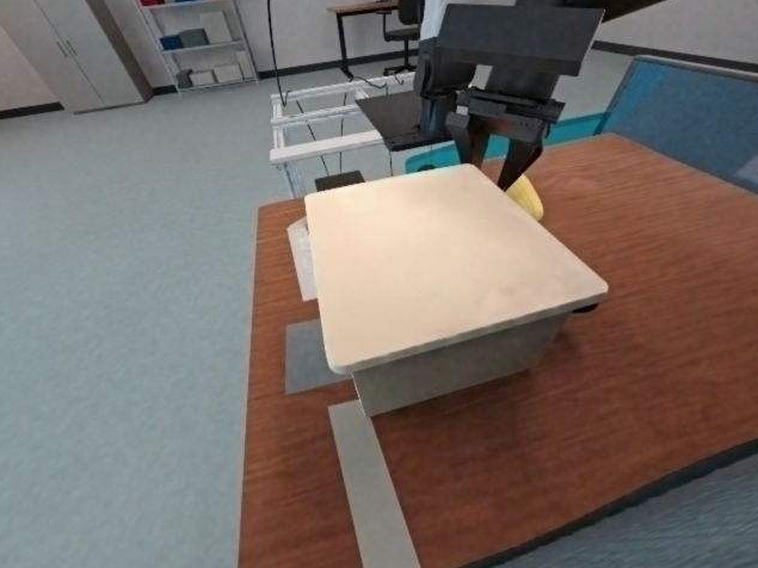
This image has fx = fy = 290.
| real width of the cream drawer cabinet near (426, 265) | 14.9 centimeters |
